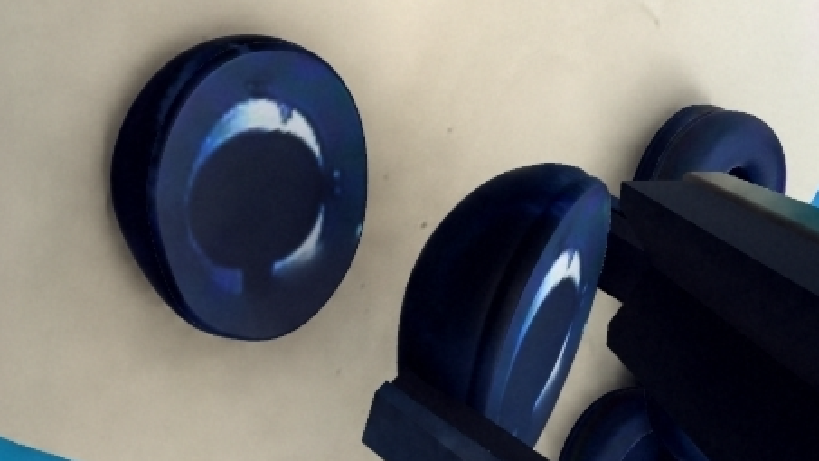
**Question:** gap between jaw tips and the point at (536, 378)? In inches, please. A rough figure will do.
**Answer:** 6 in

**Question:** Measure how far the point at (546, 28) is from the gripper's fingertips. In inches, please. A rough figure will do.
**Answer:** 11 in

**Question:** How far sideways, vertically and forward or back is the point at (586, 257) from the tool tip? In inches, please. A rough figure will do.
**Answer:** right by 3 in, down by 1 in, forward by 5 in

